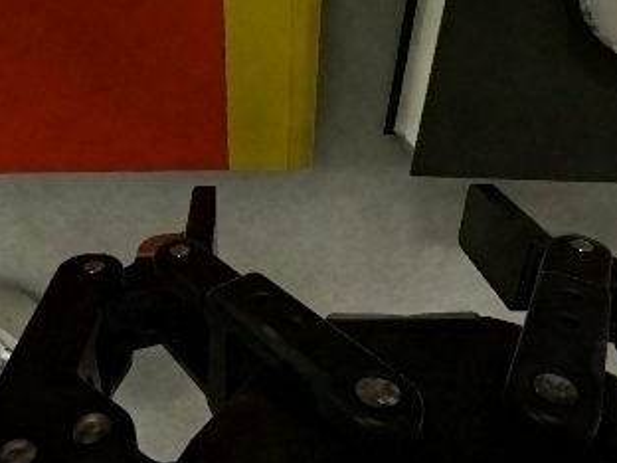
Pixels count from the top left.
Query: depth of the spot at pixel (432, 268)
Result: 28.7 centimeters.
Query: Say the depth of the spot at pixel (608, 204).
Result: 27.7 centimeters.
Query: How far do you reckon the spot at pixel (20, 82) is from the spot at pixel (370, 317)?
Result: 15.5 centimeters.
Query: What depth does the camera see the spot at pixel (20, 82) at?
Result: 17.5 centimeters.
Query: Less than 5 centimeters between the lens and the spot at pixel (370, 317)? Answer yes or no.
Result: No.
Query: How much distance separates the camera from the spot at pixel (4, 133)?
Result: 18.4 centimeters.
